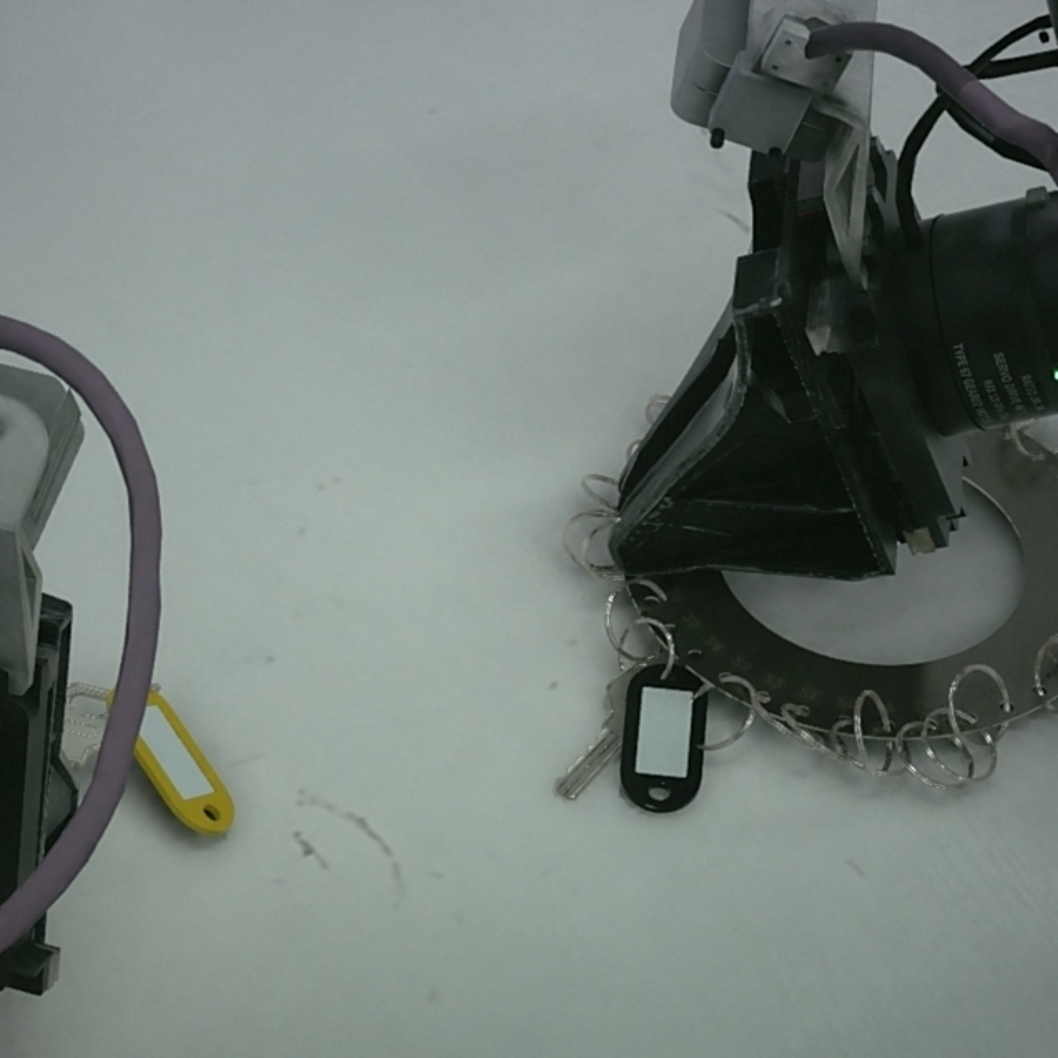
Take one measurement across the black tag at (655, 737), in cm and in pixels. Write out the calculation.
Real size: about 2.2 cm
Edge pixels: (622, 735), (705, 742)
Apparent size = sqrt((705 - 622)^2 + (742 - 735)^2) = 83 px
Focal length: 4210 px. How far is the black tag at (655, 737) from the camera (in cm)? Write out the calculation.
Depth = focal length * real size / apparent size = 4210 * 2.2 / 83 = 111.6 cm
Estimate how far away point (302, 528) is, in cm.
118.9
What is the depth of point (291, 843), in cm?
110.4
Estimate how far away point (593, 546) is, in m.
1.182
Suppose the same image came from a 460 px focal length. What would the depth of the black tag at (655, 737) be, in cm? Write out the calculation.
Depth = focal length * real size / apparent size = 460 * 2.2 / 83 = 12.2 cm
